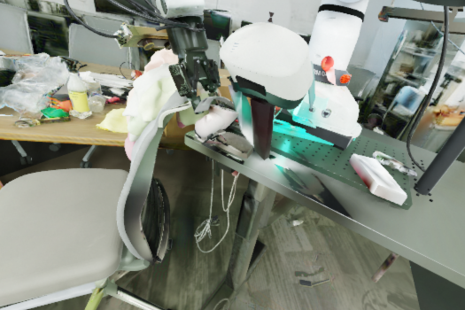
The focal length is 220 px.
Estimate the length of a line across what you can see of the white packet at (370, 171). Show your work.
Real size ≈ 13.9 cm
Edge pixels: (355, 154), (397, 203)
Size in the image = √((397 - 355)² + (203 - 154)²) = 65 px
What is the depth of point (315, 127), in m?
0.557
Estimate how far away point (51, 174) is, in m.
0.832
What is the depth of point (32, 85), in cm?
88.3
